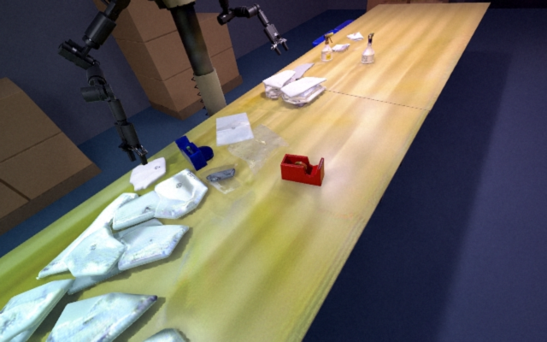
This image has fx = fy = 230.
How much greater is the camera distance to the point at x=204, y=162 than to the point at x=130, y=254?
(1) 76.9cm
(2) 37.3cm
(2)
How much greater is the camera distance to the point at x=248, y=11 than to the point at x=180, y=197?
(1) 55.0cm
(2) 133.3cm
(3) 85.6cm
(1)
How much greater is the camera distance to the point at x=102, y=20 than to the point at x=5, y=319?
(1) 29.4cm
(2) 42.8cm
(1)
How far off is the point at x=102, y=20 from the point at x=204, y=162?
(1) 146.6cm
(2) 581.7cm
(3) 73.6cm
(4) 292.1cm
(3)
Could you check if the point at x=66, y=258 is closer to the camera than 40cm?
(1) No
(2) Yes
(1)
